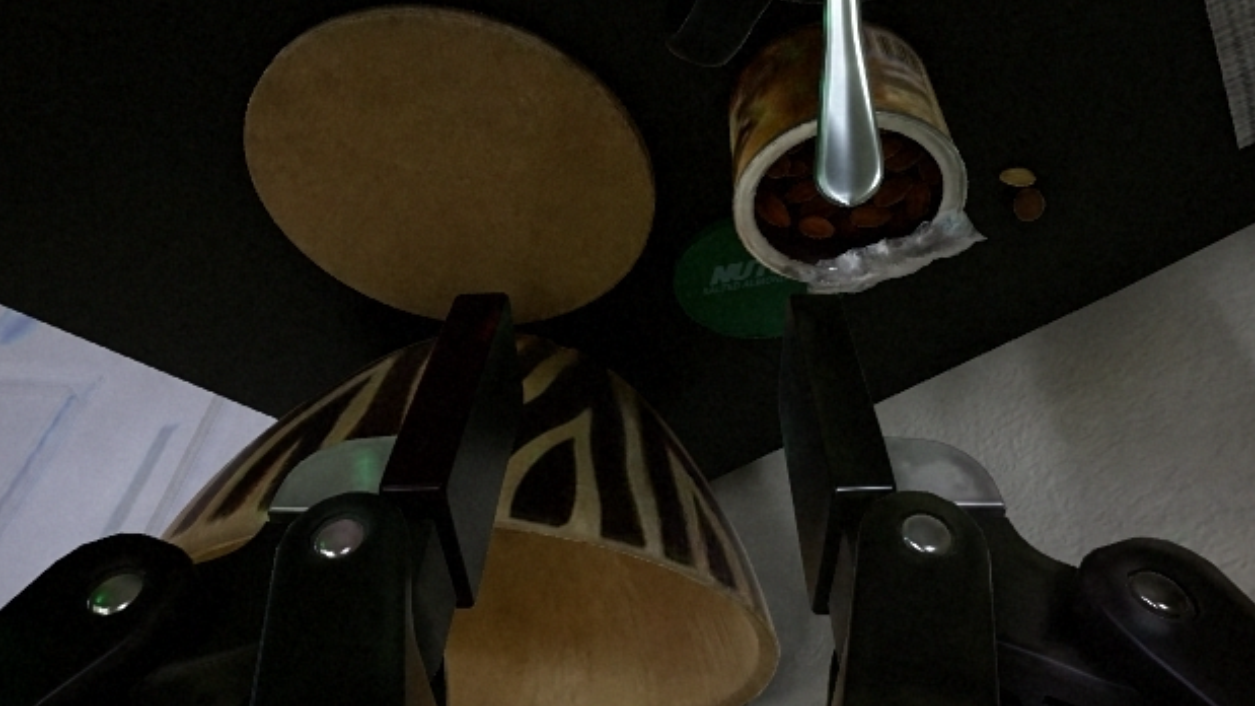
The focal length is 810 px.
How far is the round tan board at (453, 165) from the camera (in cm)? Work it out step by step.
Actual size ~ 18.0 cm
Edges: (249, 97), (650, 231)
Size in pixels = sqrt((650 - 249)**2 + (231 - 97)**2) = 423 px
Depth = focal length * actual size / size in pixels = 810 * 18.0 / 423 = 34.5 cm
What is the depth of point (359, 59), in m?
0.32
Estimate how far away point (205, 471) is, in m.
1.05
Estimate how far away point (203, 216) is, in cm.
39.7
